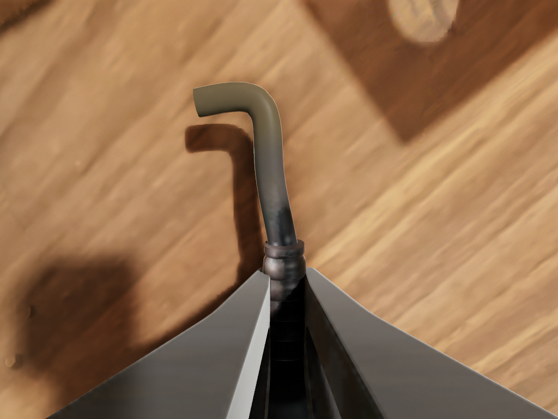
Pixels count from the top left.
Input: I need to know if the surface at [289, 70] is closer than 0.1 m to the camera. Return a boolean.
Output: True
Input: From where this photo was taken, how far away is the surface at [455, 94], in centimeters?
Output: 8.3 cm.
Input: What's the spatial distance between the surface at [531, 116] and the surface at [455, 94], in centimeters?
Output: 2.2 cm.
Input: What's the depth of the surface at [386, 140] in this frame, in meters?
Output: 0.086 m.
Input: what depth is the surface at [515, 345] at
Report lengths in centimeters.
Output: 10.2 cm.
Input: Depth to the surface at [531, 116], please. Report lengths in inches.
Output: 3.3 in.
